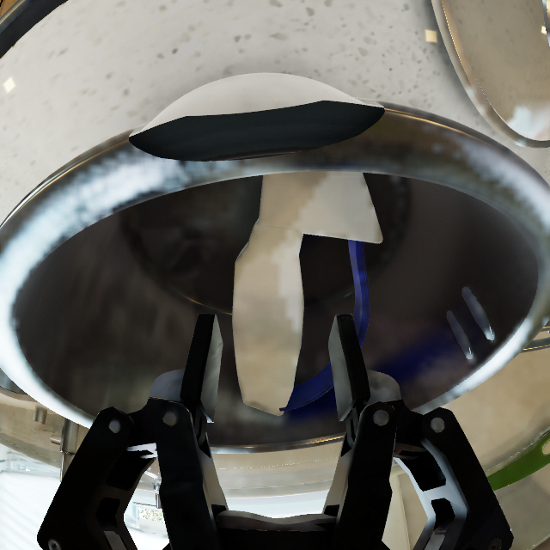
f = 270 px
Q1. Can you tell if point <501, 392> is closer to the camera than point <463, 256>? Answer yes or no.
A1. no

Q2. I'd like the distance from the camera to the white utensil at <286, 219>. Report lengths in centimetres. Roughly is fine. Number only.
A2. 10

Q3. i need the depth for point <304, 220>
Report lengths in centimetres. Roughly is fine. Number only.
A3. 10

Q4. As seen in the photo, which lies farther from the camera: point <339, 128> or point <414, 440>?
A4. point <414, 440>

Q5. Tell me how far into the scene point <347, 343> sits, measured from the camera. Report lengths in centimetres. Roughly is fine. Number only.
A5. 9

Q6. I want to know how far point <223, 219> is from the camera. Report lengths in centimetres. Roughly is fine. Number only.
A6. 14

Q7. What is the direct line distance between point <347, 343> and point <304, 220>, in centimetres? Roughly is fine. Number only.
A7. 5

